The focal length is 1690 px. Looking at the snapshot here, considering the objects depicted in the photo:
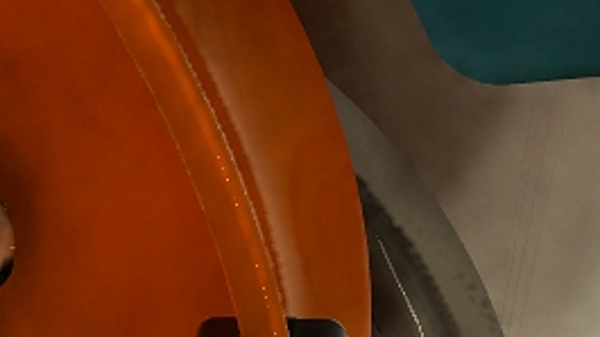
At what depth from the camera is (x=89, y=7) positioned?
195mm

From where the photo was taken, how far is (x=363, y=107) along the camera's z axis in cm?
22.0

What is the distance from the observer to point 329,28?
217 mm

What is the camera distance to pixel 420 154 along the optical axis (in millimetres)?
219

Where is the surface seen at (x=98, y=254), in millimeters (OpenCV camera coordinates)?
(-24, 10, 208)

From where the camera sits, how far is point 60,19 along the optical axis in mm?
197

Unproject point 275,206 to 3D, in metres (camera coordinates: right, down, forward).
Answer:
(-0.002, 0.004, 0.169)

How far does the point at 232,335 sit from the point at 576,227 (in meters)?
0.070

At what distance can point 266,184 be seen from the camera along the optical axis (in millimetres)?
167

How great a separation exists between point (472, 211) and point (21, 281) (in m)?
0.058

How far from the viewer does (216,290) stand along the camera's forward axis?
0.200 metres

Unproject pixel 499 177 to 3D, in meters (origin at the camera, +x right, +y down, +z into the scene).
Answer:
(0.026, 0.001, 0.215)

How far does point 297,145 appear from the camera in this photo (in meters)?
0.174

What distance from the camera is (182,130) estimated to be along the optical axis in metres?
0.144
